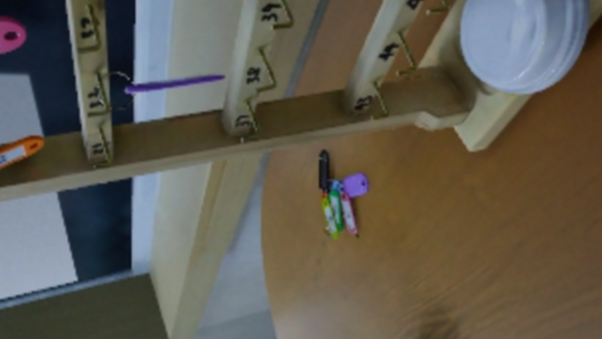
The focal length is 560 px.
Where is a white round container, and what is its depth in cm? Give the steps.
Pixel: (523, 38)
Edge pixels: (460, 24), (581, 24)
Apparent size = 581 - 460 = 121 px
Physical size ≈ 7.3 cm
Distance = focal length · physical size / apparent size = 560 · 7.3 / 121 = 33.8 cm
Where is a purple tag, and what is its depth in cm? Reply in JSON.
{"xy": [214, 76], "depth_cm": 27.2}
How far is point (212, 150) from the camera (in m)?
0.351
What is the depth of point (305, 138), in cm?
37.5
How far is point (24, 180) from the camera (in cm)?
31.8
